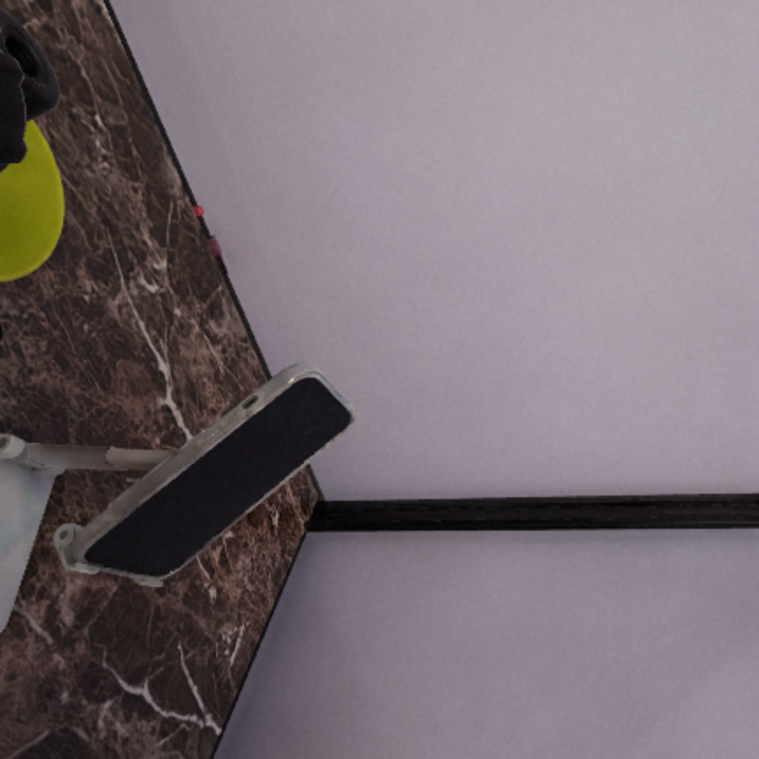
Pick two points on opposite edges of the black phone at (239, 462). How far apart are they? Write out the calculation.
Real span ≈ 15.4 cm
Opposite edges: (102, 572), (334, 386)
Apparent span = sqrt((334 - 102)^2 + (572 - 386)^2) = 297 px
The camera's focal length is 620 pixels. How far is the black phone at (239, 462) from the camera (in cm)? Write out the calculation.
Depth = focal length * real span / apparent span = 620 * 15.4 / 297 = 32.1 cm
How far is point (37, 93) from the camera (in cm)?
11.6
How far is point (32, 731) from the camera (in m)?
0.390
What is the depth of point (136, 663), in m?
0.480
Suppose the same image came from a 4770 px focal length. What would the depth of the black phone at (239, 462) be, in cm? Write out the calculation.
Depth = focal length * real span / apparent span = 4770 * 15.4 / 297 = 247.3 cm
